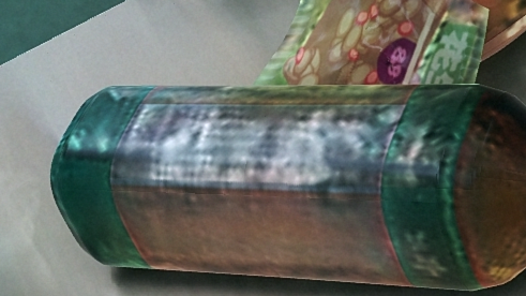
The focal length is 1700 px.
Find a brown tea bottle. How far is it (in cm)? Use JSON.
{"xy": [145, 175], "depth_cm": 62.1}
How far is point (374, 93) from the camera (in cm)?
60.8
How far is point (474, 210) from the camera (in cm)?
57.2
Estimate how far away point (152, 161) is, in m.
0.621
